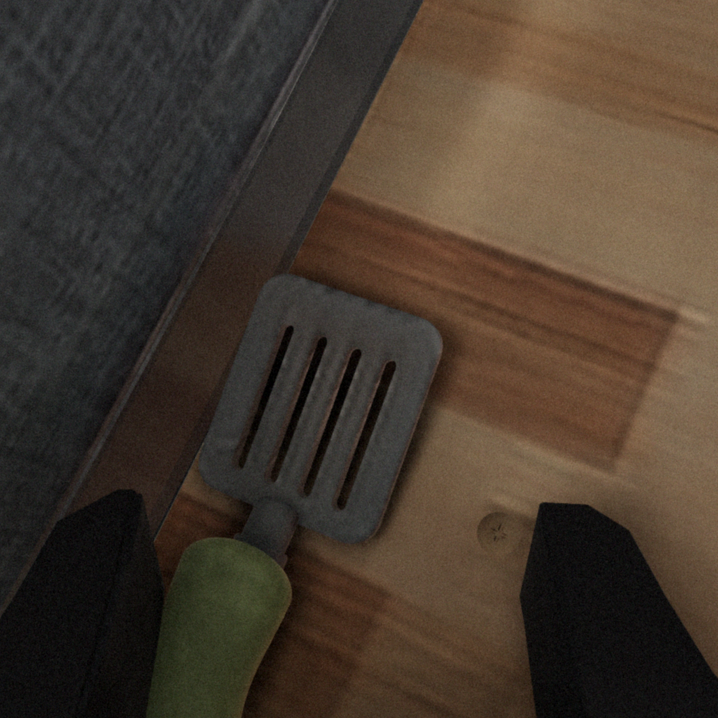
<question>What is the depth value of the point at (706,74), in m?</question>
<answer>approx. 0.164 meters</answer>
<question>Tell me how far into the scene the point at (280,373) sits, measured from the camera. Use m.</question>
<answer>approx. 0.149 meters</answer>
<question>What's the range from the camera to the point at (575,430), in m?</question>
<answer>approx. 0.148 meters</answer>
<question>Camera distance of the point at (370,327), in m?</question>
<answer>approx. 0.147 meters</answer>
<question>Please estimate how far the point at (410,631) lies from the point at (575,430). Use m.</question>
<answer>approx. 0.042 meters</answer>
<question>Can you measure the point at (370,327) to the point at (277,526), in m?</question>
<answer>approx. 0.035 meters</answer>
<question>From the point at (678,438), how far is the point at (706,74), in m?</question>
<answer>approx. 0.068 meters</answer>
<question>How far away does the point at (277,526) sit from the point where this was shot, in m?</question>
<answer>approx. 0.143 meters</answer>
